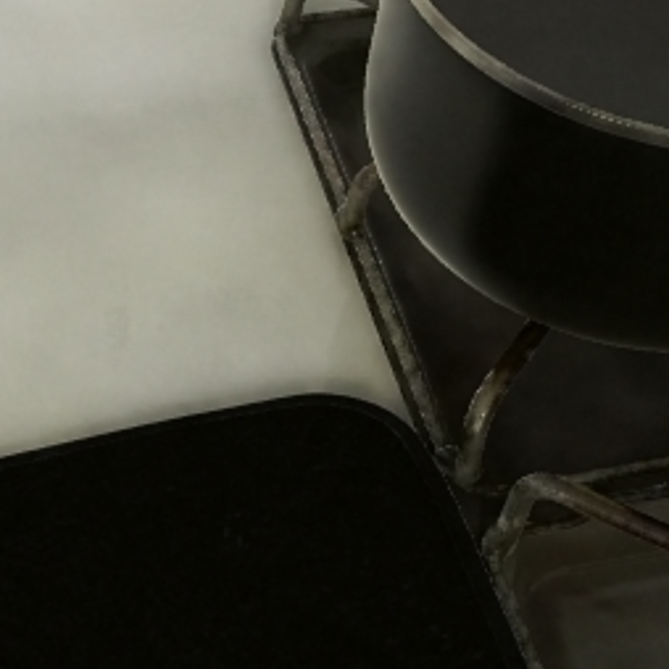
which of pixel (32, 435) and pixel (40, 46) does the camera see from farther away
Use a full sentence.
Checking pixel (32, 435) against pixel (40, 46), the farther from the camera turns out to be pixel (40, 46).
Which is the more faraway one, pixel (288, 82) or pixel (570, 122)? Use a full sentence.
Between pixel (288, 82) and pixel (570, 122), the greater distance from the camera belongs to pixel (288, 82).
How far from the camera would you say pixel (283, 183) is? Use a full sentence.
From the lens, pixel (283, 183) is about 59.1 cm away.
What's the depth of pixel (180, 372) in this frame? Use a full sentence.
Pixel (180, 372) lies at roughly 53.4 cm from the camera.
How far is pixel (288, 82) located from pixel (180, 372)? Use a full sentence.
Taking depth into account, pixel (288, 82) and pixel (180, 372) are 13.5 cm apart.
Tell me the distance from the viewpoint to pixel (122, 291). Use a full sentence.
In camera coordinates, pixel (122, 291) has a depth of 55.3 cm.
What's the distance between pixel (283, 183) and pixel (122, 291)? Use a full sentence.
The distance separating pixel (283, 183) and pixel (122, 291) is roughly 7.1 cm.
